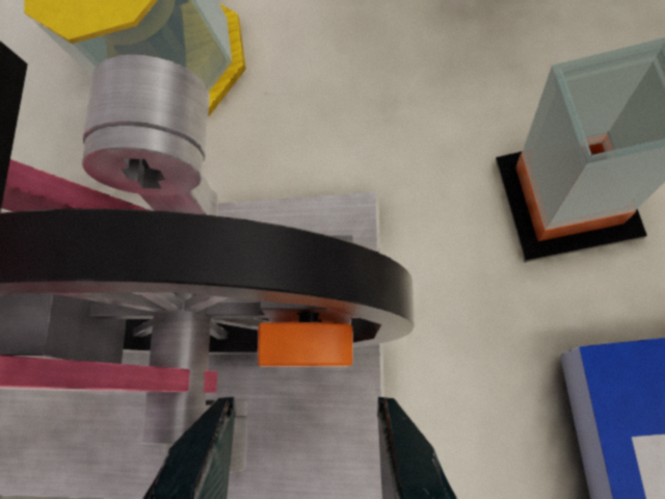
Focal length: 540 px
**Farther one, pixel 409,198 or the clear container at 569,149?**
Pixel 409,198.

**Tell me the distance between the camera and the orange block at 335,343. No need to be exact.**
Around 5 in.

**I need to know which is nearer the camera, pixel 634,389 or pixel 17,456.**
Pixel 634,389.

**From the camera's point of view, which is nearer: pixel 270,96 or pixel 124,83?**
Pixel 124,83.

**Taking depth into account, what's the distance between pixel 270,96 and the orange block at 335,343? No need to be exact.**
Around 7 in.

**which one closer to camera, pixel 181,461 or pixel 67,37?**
Pixel 181,461.

